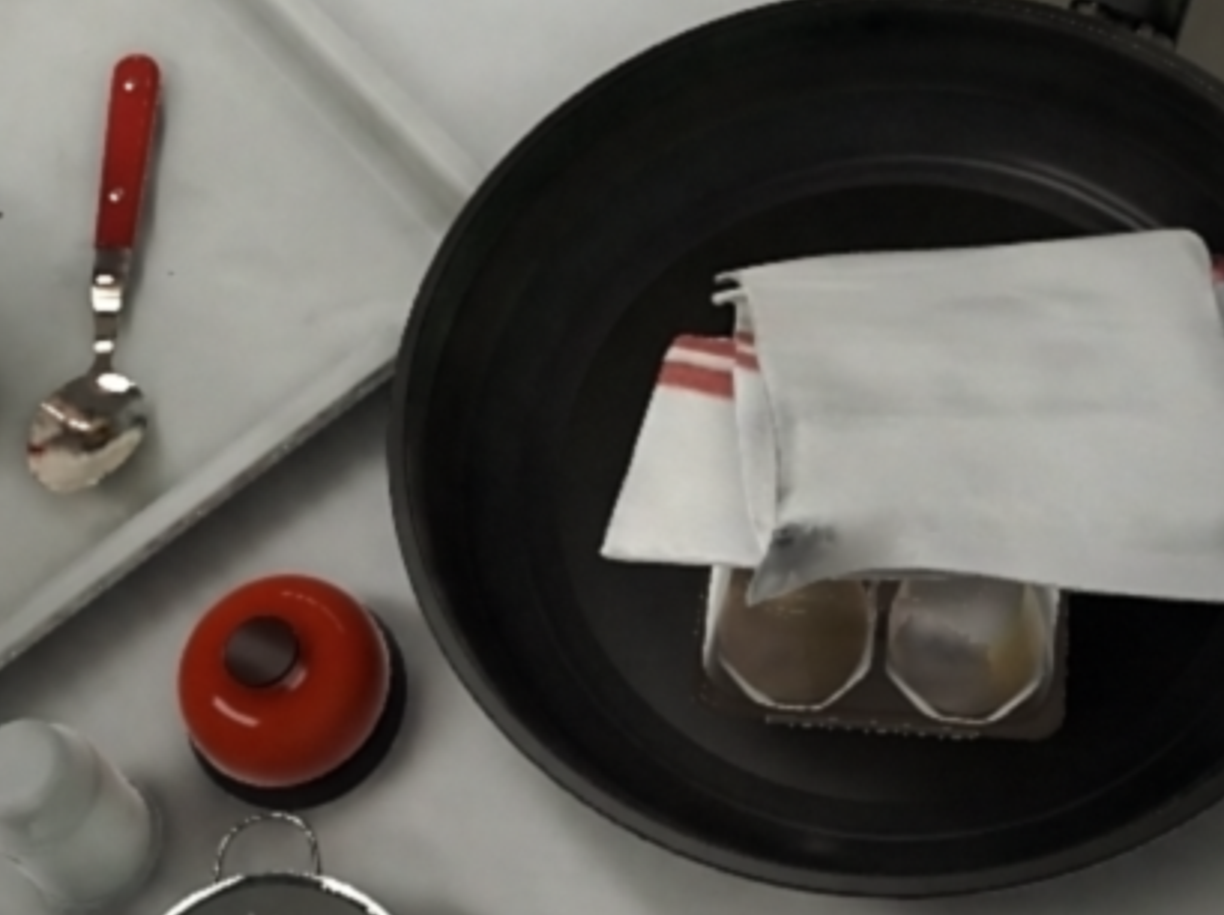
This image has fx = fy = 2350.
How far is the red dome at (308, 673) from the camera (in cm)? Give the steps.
Real size ≈ 7.2 cm
Endpoints: (206, 775), (372, 610)
Size in the image = sqrt((372 - 206)^2 + (775 - 610)^2) = 234 px
Depth = focal length * real size / size in the image = 2350 * 7.2 / 234 = 72.3 cm
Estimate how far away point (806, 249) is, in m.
0.806
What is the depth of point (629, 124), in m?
0.803
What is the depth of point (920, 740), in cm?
70.6
